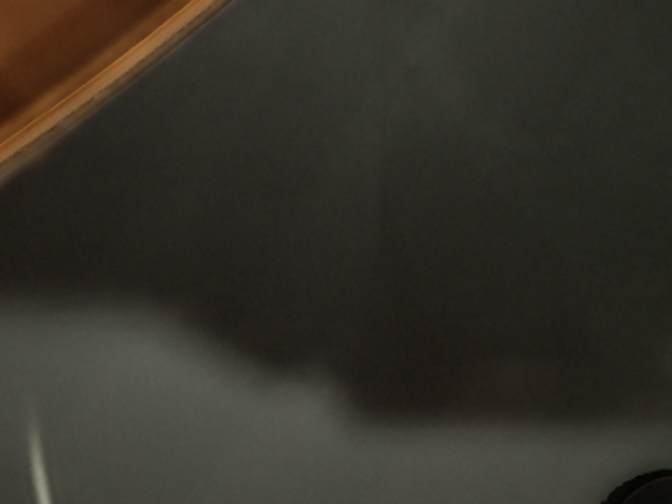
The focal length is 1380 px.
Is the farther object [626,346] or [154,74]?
[626,346]

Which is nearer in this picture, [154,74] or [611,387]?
[154,74]

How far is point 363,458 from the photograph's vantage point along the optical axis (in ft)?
0.561

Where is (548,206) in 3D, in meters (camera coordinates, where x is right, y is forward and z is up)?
(0.026, 0.166, 0.006)

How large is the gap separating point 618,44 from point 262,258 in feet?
0.161

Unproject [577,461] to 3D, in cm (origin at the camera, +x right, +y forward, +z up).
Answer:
(3.1, 17.7, -2.7)

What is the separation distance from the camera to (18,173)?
0.154 metres

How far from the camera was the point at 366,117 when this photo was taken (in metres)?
0.159

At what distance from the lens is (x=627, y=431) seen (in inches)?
6.96

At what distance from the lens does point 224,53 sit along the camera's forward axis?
0.154 meters

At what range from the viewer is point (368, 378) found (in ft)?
0.552

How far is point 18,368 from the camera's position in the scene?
0.160 metres

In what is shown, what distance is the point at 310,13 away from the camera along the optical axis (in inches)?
6.07

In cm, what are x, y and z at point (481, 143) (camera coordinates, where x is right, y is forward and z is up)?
(1.7, 16.2, 1.3)

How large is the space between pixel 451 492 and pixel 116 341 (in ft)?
0.153

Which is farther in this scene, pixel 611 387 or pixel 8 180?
pixel 611 387

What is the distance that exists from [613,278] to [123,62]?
2.55 inches

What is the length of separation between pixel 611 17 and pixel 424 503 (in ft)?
0.211

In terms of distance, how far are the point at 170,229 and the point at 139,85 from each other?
17 mm

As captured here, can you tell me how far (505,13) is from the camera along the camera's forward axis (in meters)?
0.158
